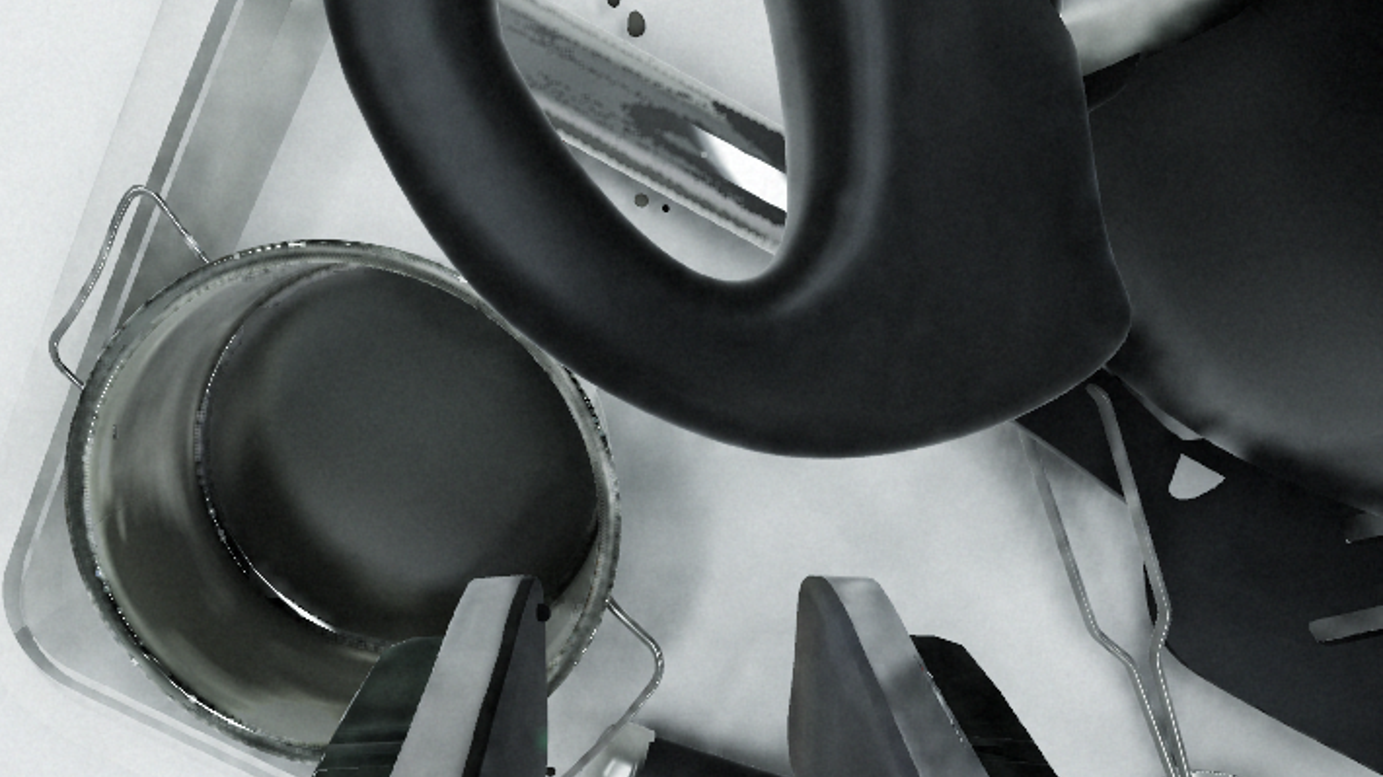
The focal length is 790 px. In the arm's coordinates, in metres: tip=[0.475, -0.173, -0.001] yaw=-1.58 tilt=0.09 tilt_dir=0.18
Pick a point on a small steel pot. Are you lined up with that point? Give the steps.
Small steel pot: at (310, 499)
Where the gripper would land: (659, 422)
Error right in the picture ≈ -0.078 m
Error up in the picture ≈ -0.019 m
Picture right, in the arm's axes = (cos(yaw), sin(yaw)) = (cos(-1.58), sin(-1.58)) = (-0.009, -1.000)
Picture up, in the arm's axes = (-sin(yaw), cos(yaw)) = (1.000, -0.009)
Move = error right × picture right + error up × picture up = -0.078 × (-0.009, -1.000) + (-0.019) × (1.000, -0.009) = (-0.018, 0.078) m
Target = tip + move = (0.475, -0.173) + (-0.018, 0.078) = (0.457, -0.095) m
Distance to move = √((-0.018)² + 0.078²) = 0.080 m
Lined up (within 0.02 m)? 0.080 ≥ 0.02, so no
